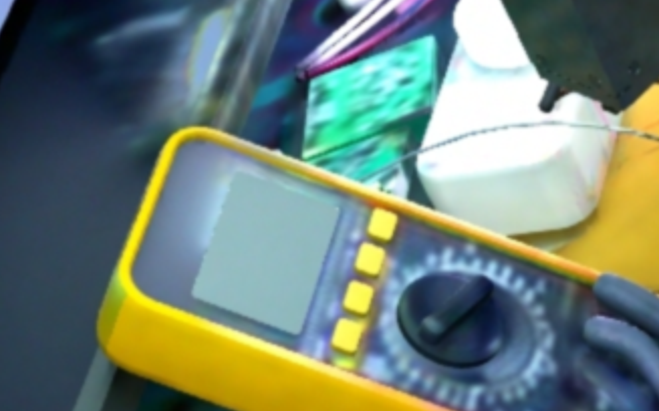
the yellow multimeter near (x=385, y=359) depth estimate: 996 millimetres
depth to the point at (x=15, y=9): 1228 millimetres
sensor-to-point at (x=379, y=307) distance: 1009 millimetres
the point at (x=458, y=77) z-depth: 1164 millimetres
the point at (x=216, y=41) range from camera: 1156 millimetres
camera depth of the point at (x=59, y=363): 1051 millimetres
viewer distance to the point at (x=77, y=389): 1037 millimetres
